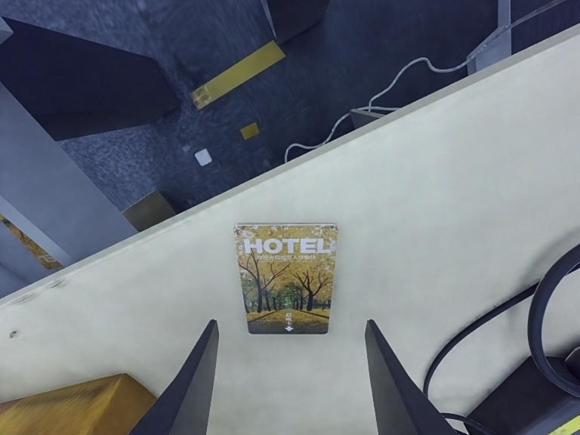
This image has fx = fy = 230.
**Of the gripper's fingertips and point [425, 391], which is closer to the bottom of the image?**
point [425, 391]

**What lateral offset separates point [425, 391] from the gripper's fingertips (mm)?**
right: 109 mm

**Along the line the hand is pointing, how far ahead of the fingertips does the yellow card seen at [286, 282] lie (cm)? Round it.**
2 cm

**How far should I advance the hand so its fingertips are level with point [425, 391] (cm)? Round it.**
3 cm

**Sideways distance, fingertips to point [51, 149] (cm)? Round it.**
left: 19 cm

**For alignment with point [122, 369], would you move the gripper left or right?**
left

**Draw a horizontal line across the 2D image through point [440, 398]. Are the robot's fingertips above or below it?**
above

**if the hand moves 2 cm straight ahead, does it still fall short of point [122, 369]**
yes

